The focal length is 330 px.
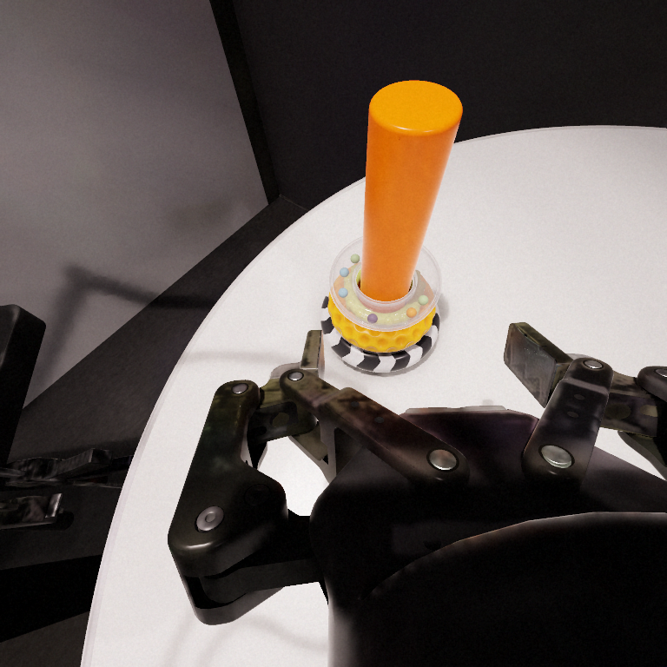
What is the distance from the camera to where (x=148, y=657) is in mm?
210

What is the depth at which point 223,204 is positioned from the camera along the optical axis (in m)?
1.740

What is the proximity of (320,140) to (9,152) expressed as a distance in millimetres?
1087

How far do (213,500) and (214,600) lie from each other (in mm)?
21

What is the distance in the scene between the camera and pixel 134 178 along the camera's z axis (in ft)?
4.359

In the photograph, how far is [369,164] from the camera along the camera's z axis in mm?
162

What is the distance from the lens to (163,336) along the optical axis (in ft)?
5.240

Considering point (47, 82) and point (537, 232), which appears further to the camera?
point (47, 82)

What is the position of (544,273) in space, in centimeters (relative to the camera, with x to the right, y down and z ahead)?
(20.7, -5.9, 32.7)

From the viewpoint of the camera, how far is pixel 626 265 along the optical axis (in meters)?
0.325

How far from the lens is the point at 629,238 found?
0.340 meters

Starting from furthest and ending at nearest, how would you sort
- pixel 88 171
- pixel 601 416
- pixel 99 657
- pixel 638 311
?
pixel 88 171 → pixel 638 311 → pixel 99 657 → pixel 601 416

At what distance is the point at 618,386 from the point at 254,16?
1.709 meters

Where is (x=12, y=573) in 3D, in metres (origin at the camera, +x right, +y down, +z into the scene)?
(-0.406, 0.304, 0.421)

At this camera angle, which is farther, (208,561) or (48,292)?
(48,292)

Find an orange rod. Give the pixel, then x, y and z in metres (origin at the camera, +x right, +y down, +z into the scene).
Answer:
(426,109), at (0.039, -0.094, 0.140)

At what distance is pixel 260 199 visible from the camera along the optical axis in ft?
6.311

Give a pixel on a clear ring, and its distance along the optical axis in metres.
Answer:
[346,288], 0.236 metres

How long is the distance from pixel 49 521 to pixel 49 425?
142.7cm
